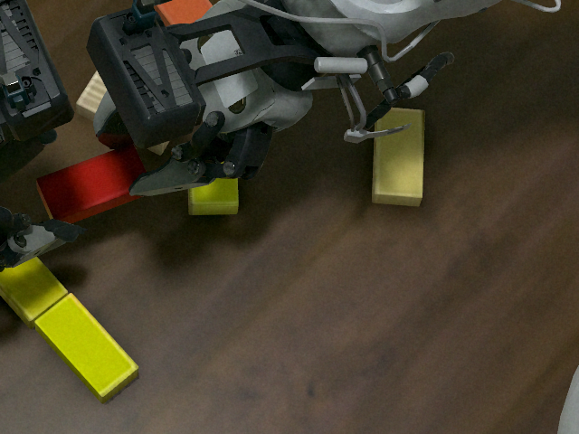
the long yellow block near (69, 325) grasp width (mm) = 29
the red block near (71, 192) depth estimate (mm) = 1135
the long yellow block near (69, 325) real-world length (mm) = 63
the long yellow block near (69, 325)–the red block near (71, 192) distance (mm) = 80
